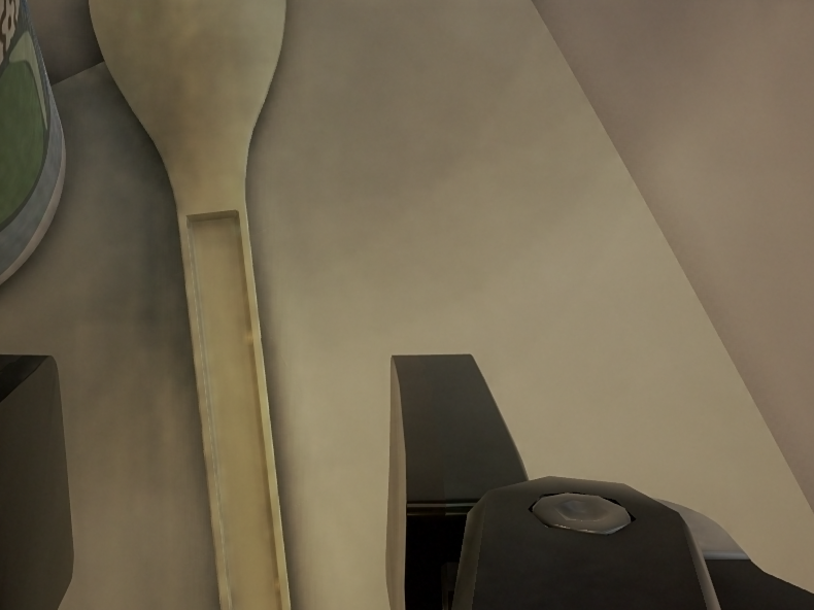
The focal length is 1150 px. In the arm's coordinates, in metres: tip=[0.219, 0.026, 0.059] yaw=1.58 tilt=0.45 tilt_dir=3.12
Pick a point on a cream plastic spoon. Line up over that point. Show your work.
Cream plastic spoon: at (194, 117)
Spot straight below the gripper: (274, 509)
Offset right in the picture ≈ -0.014 m
Offset up in the picture ≈ 0.069 m
Picture right, in the arm's axes = (cos(yaw), sin(yaw)) = (cos(1.58), sin(1.58)) = (-0.009, 1.000)
Picture up, in the arm's axes = (-sin(yaw), cos(yaw)) = (-1.000, -0.009)
Move = offset right × picture right + offset up × picture up = -0.014 × (-0.009, 1.000) + 0.069 × (-1.000, -0.009) = (-0.069, -0.015) m
New position = tip + move = (0.219, 0.026) + (-0.069, -0.015) = (0.150, 0.011) m
Length of the move = √((-0.069)² + (-0.015)²) = 0.071 m
Already lined up (within 0.02 m)? 0.071 ≥ 0.02, so no
